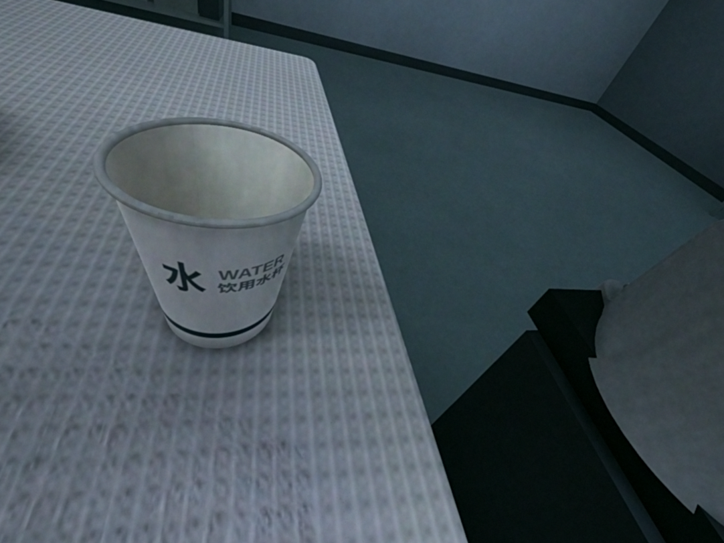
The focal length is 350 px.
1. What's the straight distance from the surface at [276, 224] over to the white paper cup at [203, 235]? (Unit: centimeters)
2.3 cm
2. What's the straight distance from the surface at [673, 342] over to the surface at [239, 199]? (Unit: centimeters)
22.0 cm
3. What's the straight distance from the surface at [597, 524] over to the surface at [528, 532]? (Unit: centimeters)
5.9 cm
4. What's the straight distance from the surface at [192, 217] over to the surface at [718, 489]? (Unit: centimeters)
23.1 cm
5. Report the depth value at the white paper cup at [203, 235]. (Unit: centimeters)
11.3 cm
